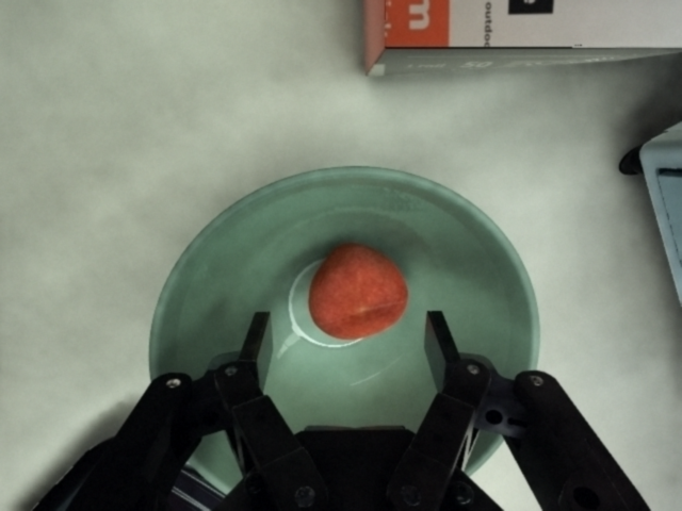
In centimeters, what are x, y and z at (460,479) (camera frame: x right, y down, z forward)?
(3.2, 5.9, 10.8)

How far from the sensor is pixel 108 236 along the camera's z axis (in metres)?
0.237

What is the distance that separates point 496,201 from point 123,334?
246 mm

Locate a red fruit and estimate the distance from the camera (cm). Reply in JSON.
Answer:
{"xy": [357, 286], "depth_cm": 20.0}

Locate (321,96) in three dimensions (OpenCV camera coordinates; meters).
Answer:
(-0.011, -0.090, 0.230)

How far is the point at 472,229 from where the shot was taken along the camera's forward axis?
0.174 m

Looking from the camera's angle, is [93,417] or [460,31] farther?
[93,417]

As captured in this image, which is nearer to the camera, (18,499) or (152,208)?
(152,208)

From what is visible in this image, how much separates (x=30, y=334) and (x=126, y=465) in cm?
18.8

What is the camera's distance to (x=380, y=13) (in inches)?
6.88

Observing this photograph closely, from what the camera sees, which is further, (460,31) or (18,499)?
(18,499)

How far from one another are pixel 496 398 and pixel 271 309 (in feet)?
0.464

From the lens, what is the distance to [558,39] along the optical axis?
0.178 m

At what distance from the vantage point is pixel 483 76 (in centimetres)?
23.7

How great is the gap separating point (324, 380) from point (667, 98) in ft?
0.898

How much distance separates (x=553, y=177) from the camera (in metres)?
0.256

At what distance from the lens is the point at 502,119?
0.244 meters

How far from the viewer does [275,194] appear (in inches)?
6.11
